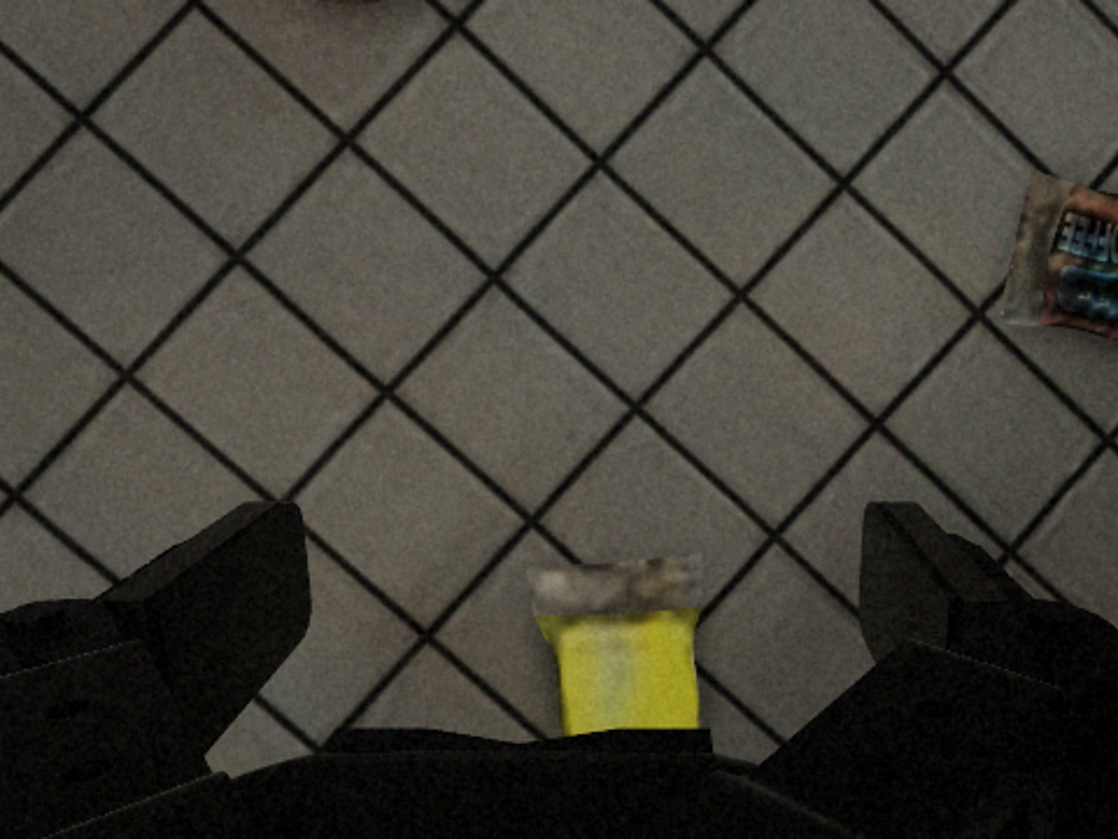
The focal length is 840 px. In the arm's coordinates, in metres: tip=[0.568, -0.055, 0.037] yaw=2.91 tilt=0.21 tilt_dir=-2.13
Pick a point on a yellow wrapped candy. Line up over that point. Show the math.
Yellow wrapped candy: at (646, 670)
Spot straight below the gripper: (591, 492)
Offset right in the image ≈ 0.013 m
Offset up in the image ≈ -0.042 m
Image right, in the arm's axes = (cos(yaw), sin(yaw)) = (cos(2.91), sin(2.91)) = (-0.973, 0.230)
Image up, in the arm's axes = (-sin(yaw), cos(yaw)) = (-0.230, -0.973)
Move = offset right × image right + offset up × image up = 0.013 × (-0.973, 0.230) + (-0.042) × (-0.230, -0.973) = (-0.003, 0.044) m
Goal = tip + move = (0.568, -0.055) + (-0.003, 0.044) = (0.565, -0.011) m
Length of the move = √((-0.003)² + 0.044²) = 0.044 m
Lined up before the move (within 0.02 m)? 0.044 ≥ 0.02, so no
